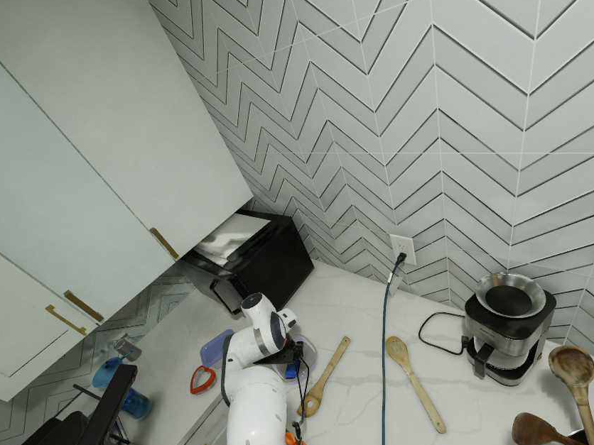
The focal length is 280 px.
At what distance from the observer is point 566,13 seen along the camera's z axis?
16.41 inches

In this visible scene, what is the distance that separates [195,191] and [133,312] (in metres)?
0.72

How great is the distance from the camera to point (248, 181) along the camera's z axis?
134.1cm

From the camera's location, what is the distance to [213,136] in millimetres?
1211

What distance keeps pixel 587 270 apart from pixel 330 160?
2.215ft

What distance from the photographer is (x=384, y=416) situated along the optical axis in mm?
746

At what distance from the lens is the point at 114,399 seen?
58.1 centimetres

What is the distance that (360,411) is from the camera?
32.10 inches

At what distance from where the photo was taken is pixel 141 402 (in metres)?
1.05

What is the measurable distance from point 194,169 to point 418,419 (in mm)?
1150

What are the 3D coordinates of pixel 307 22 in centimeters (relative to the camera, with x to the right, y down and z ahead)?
(2.4, -44.9, 67.6)

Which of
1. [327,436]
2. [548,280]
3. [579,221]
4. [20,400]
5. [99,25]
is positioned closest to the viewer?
[579,221]

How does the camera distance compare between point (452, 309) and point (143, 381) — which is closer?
point (452, 309)

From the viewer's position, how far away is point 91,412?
117.2 centimetres

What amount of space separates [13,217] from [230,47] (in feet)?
2.61

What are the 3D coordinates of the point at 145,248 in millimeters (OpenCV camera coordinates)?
(-577, 104, 1084)

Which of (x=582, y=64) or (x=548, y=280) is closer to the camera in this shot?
(x=582, y=64)
